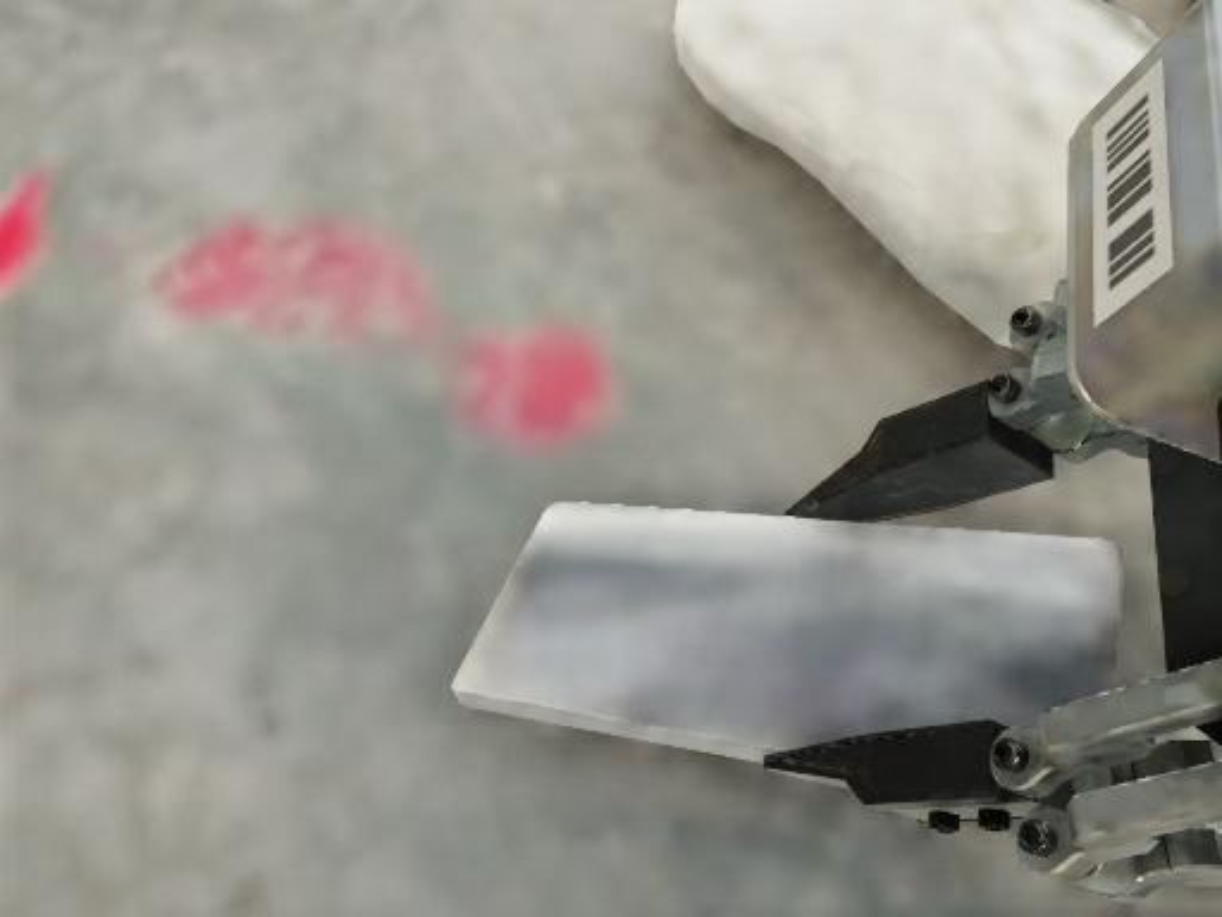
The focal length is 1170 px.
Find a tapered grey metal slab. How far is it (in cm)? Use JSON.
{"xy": [731, 593], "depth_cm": 24.4}
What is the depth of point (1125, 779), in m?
0.183
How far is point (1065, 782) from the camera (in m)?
0.179
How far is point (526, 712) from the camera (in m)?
0.242
